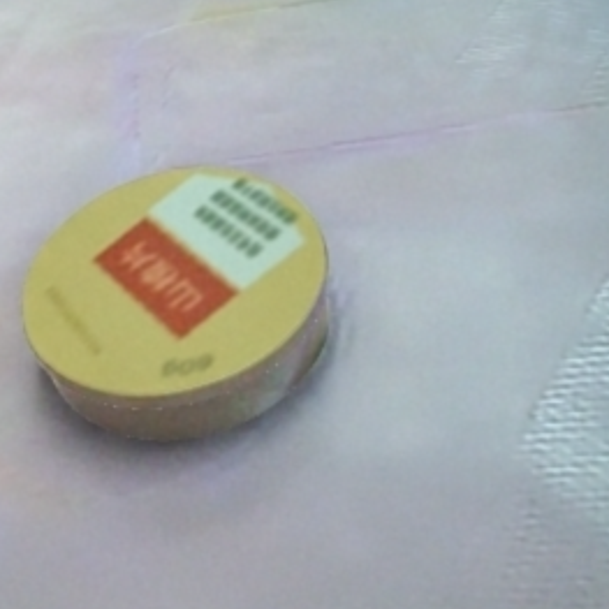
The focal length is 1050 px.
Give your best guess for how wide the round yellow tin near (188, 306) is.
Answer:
7.9 cm
